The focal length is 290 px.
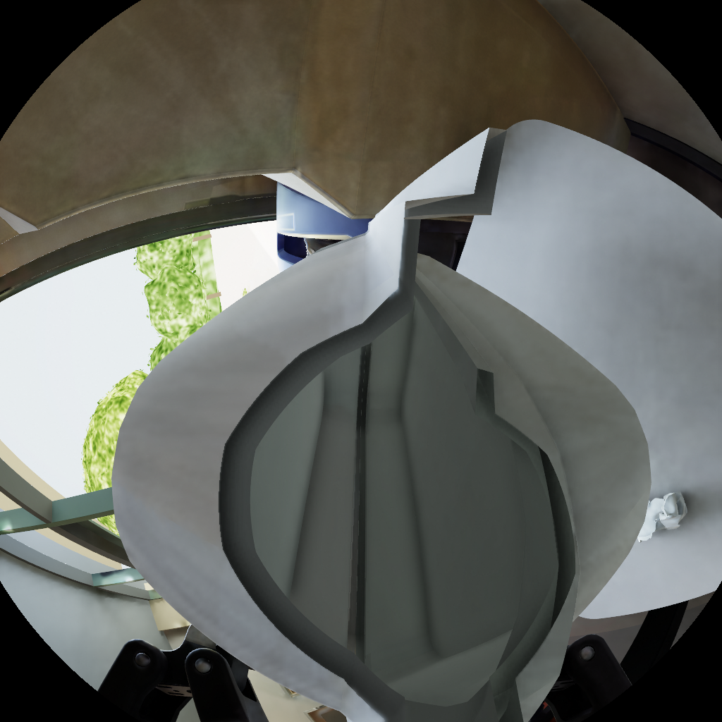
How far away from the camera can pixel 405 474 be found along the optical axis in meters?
0.17

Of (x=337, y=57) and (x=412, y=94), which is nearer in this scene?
(x=337, y=57)

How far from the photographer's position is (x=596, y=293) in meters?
0.15

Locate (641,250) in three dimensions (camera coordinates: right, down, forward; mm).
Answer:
(177, -70, 113)

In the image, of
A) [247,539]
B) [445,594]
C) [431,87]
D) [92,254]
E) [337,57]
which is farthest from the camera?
[92,254]

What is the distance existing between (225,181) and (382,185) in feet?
1.93

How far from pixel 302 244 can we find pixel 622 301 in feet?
2.59

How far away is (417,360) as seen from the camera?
0.19 m

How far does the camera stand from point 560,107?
0.723 feet

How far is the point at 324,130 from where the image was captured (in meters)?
0.18

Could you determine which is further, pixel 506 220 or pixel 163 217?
pixel 163 217

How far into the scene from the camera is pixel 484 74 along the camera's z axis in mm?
166

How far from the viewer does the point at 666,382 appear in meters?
0.12

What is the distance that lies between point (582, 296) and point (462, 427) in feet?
0.51

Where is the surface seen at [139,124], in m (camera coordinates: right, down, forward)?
(-0.157, -0.168, 0.114)

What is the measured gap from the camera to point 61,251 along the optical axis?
43.8 cm

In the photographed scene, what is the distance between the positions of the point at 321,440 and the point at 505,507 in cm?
15.4

